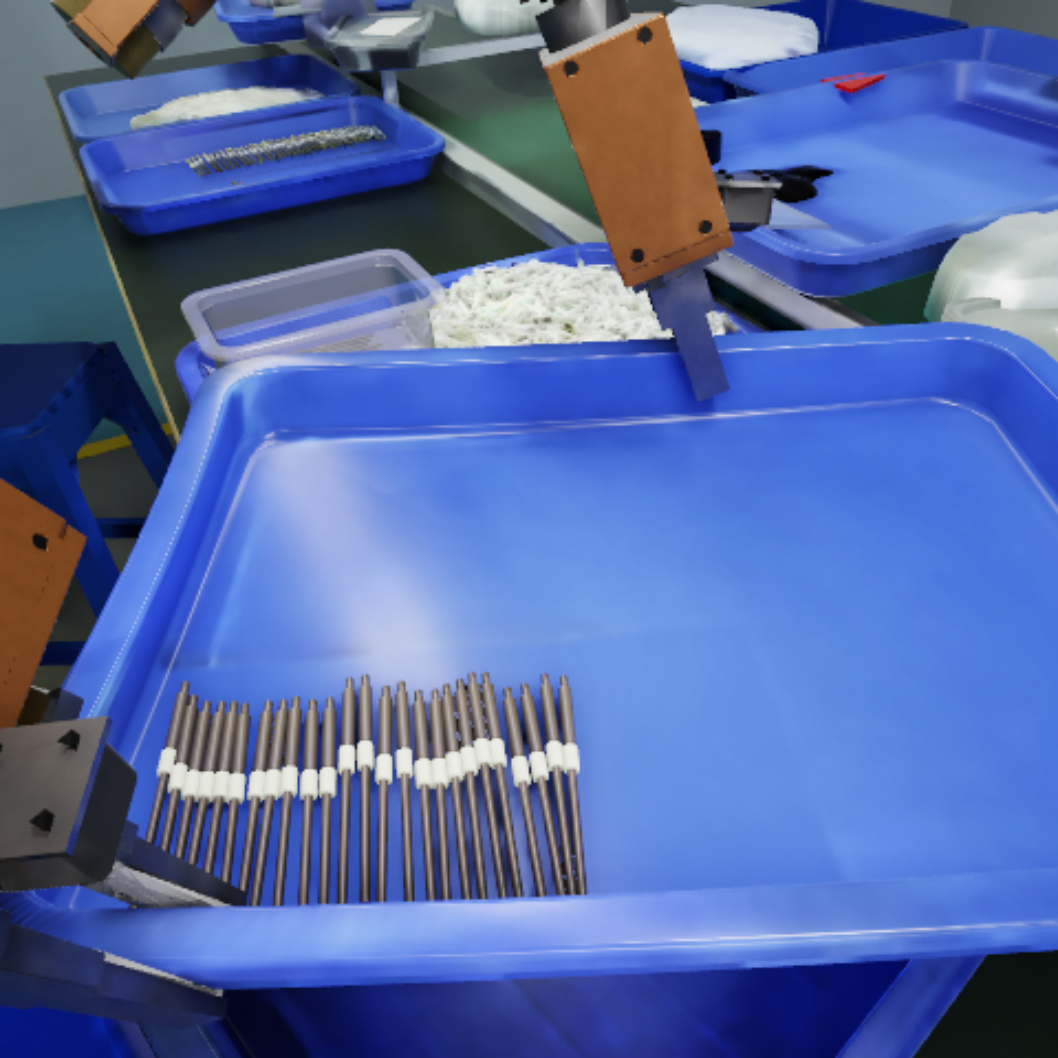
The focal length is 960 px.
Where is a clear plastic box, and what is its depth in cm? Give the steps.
Pixel: (239, 300)
Endpoints: (185, 320), (447, 294)
Apparent span = √((447 - 185)² + (320 - 294)²) = 263 px
Actual span ≈ 18.9 cm
Depth = focal length · actual span / apparent span = 960 · 18.9 / 263 = 69.0 cm
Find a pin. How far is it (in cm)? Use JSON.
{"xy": [364, 743], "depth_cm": 31.5}
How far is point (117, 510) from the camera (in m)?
1.964
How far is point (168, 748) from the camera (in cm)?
31.7
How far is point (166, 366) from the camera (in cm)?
79.9
